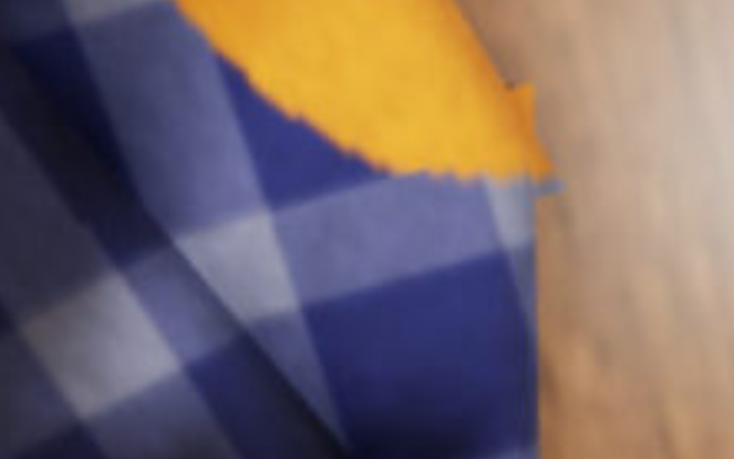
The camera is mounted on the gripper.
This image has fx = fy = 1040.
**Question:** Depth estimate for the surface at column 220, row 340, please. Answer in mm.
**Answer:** 125 millimeters

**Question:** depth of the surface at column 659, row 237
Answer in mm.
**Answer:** 125 millimeters

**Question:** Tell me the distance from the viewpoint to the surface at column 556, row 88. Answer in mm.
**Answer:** 122 millimeters

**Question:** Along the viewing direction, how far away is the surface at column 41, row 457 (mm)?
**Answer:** 132 millimeters

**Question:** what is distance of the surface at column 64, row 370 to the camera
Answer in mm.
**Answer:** 129 millimeters

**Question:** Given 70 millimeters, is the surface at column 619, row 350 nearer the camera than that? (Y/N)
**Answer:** N

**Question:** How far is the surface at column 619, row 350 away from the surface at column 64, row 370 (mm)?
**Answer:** 68 millimeters

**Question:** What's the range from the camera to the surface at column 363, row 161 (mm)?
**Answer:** 122 millimeters

